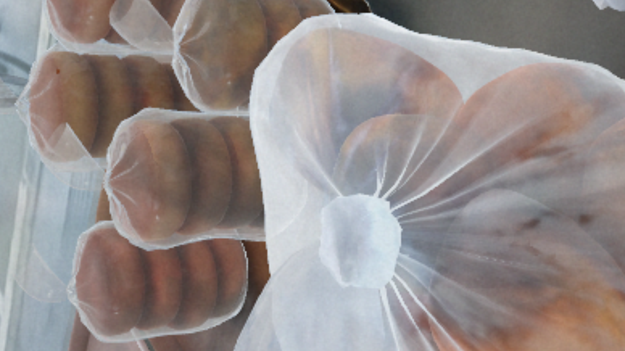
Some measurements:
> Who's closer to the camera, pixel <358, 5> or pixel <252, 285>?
That would be pixel <358, 5>.
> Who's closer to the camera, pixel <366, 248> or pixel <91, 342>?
That would be pixel <366, 248>.
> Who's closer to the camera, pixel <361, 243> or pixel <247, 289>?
That would be pixel <361, 243>.
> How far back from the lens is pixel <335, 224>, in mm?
Approximately 157 millimetres.
